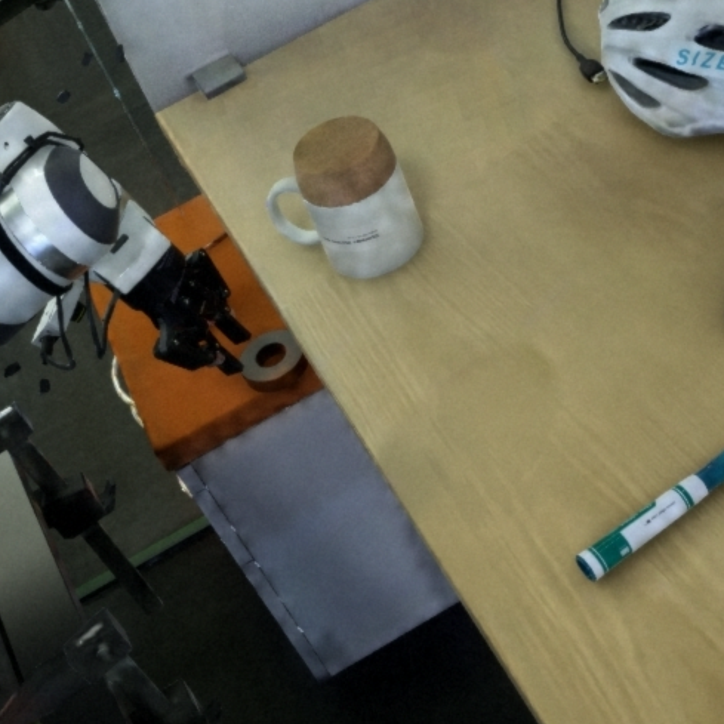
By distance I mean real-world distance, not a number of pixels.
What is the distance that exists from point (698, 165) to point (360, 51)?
43.4 cm

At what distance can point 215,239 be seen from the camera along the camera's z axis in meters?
1.51

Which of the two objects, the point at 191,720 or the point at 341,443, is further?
the point at 341,443

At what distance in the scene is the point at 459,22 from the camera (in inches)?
50.08

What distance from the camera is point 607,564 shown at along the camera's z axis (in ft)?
2.55

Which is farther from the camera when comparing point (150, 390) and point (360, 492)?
point (360, 492)

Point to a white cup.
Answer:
(345, 196)

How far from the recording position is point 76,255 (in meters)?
1.01

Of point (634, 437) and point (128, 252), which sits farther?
point (128, 252)

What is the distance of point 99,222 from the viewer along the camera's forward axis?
1009 millimetres

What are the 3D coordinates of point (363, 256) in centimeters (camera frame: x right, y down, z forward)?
(0.1, -8.9, 102.7)

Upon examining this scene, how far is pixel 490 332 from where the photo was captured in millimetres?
961

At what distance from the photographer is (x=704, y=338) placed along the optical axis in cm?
89.1

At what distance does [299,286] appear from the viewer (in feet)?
3.50

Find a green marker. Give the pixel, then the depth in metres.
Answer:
(686, 490), 0.791 metres

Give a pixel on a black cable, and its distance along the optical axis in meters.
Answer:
[595,73], 1.124 meters

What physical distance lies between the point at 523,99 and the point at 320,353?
33.9 centimetres

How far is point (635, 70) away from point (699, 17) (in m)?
0.07

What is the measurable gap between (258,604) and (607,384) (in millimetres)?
1052

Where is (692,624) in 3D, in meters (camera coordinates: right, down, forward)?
(0.200, 0.158, 0.749)
